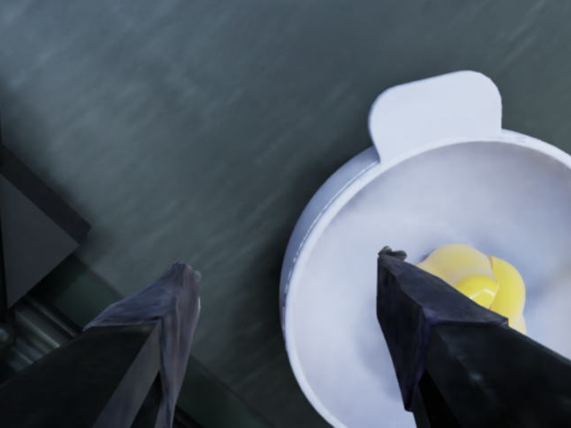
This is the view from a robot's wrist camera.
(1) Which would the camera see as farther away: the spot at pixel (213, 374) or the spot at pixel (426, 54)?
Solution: spot at pixel (213, 374)
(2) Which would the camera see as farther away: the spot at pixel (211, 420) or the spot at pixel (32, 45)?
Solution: spot at pixel (211, 420)
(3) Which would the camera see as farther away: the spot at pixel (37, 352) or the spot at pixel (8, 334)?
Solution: spot at pixel (37, 352)
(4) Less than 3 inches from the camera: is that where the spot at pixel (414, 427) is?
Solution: Nope.
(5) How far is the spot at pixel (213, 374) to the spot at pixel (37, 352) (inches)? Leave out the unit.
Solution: 2.9
